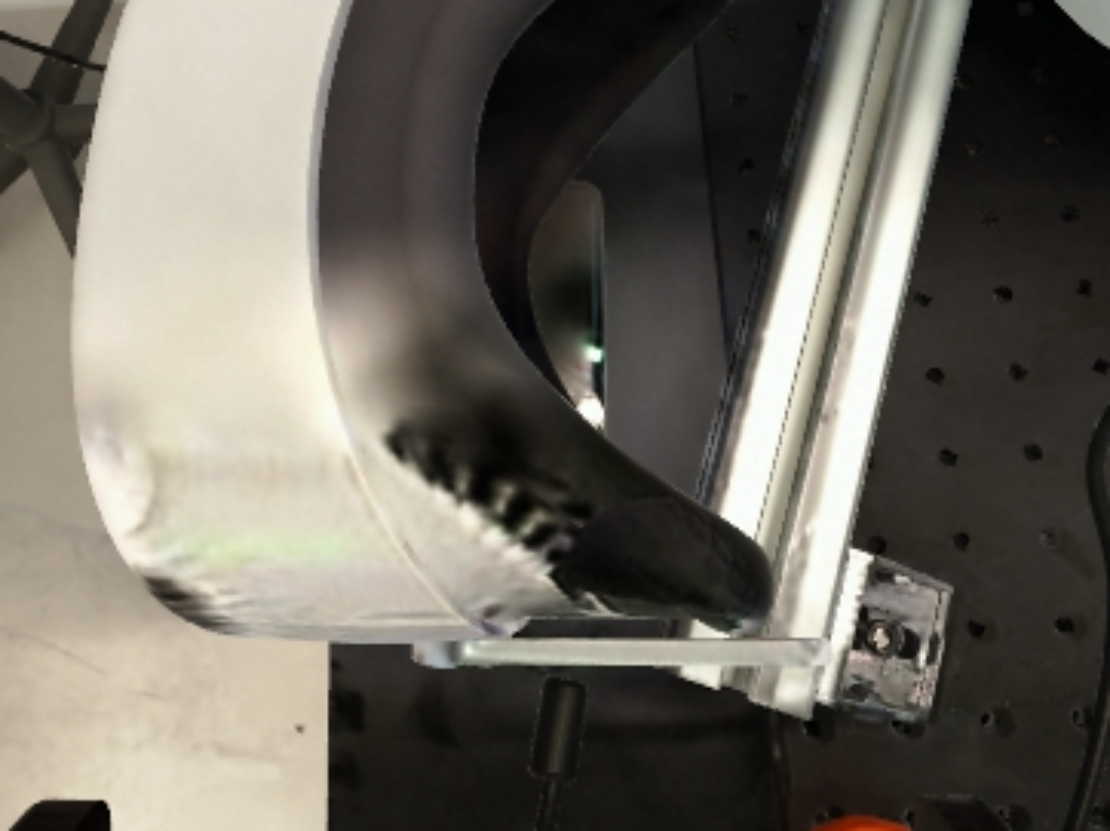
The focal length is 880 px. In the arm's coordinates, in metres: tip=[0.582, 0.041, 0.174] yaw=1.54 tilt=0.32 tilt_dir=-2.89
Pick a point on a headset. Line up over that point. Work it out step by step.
Headset: pixel (249, 320)
Where the gripper would land: (547, 684)
Gap right in the picture: about -0.046 m
Gap up in the picture: about 0.065 m
Picture right, in the arm's axes = (cos(yaw), sin(yaw)) = (cos(1.54), sin(1.54)) = (0.031, 1.000)
Picture up, in the arm's axes = (-sin(yaw), cos(yaw)) = (-1.000, 0.031)
Move = gap right * picture right + gap up * picture up = -0.046 * (0.031, 1.000) + 0.065 * (-1.000, 0.031) = (-0.066, -0.044) m
Target = tip + move = (0.582, 0.041) + (-0.066, -0.044) = (0.516, -0.003) m
Length of the move = sqrt((-0.066)^2 + (-0.044)^2) = 0.079 m
Lined up before the move (within 0.02 m)? 0.079 >= 0.02, so no
